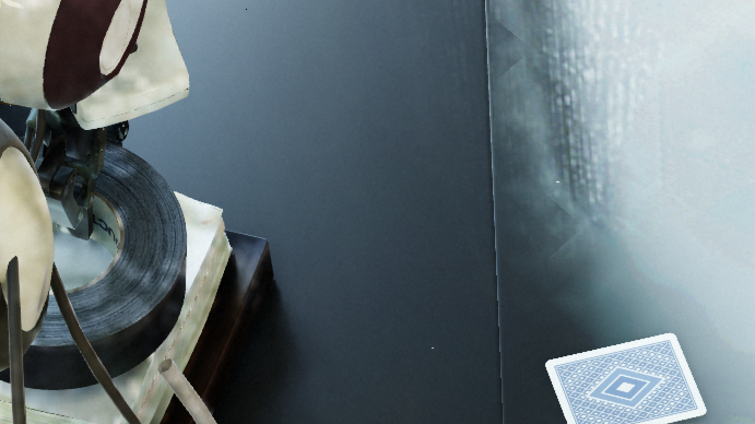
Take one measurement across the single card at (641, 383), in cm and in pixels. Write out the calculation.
Actual span ~ 8.9 cm
Endpoints: (559, 403), (691, 372)
Span in the image = sqrt((691 - 559)**2 + (403 - 372)**2) = 136 px
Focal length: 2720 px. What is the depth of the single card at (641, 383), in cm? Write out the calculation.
Distance = focal length * actual span / span in the image = 2720 * 8.9 / 136 = 178.0 cm
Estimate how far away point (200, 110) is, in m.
1.837
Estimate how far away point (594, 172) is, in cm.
182.3
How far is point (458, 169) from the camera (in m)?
1.819
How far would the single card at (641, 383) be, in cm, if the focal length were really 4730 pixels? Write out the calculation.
Distance = focal length * actual span / span in the image = 4730 * 8.9 / 136 = 309.5 cm
